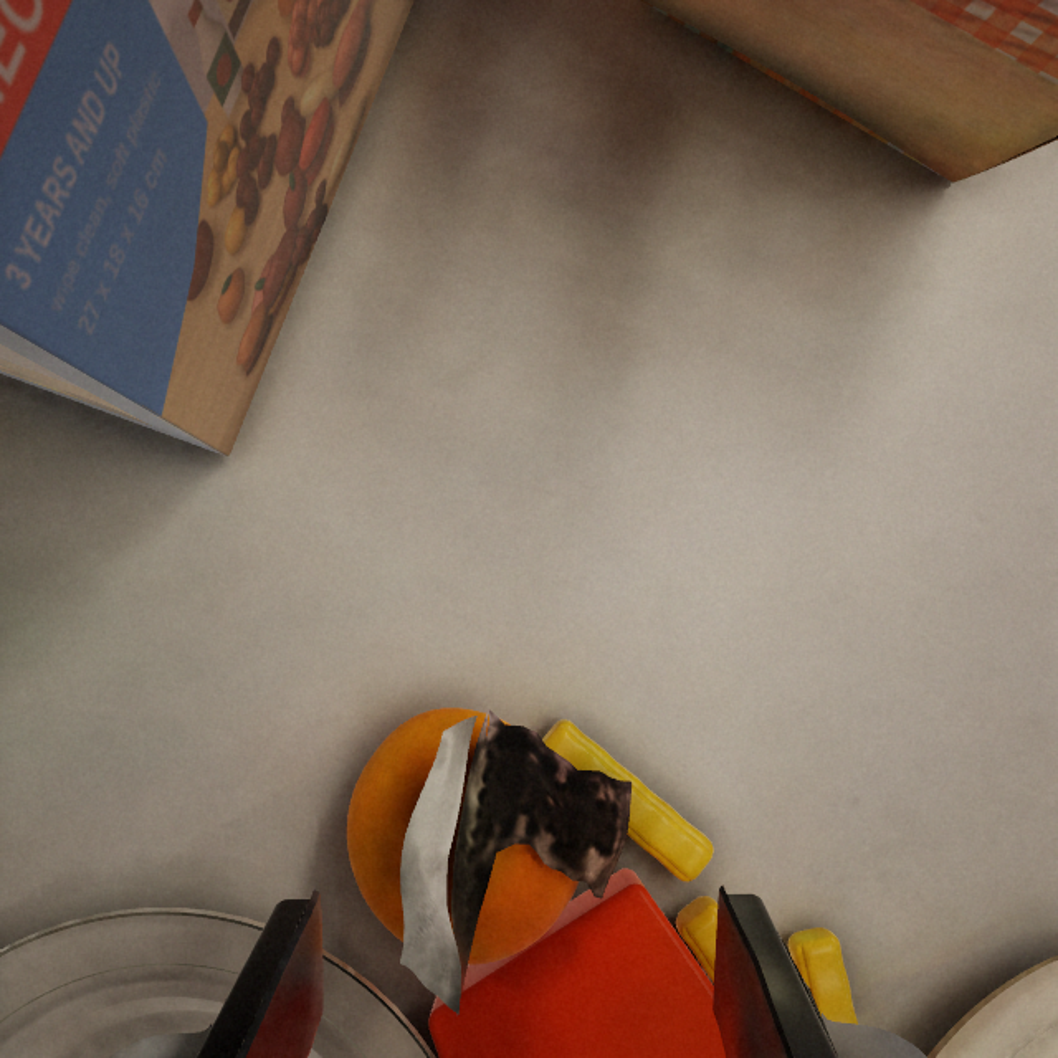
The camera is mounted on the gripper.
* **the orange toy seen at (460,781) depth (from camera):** 16.2 centimetres.
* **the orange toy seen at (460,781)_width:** 5.5 centimetres.
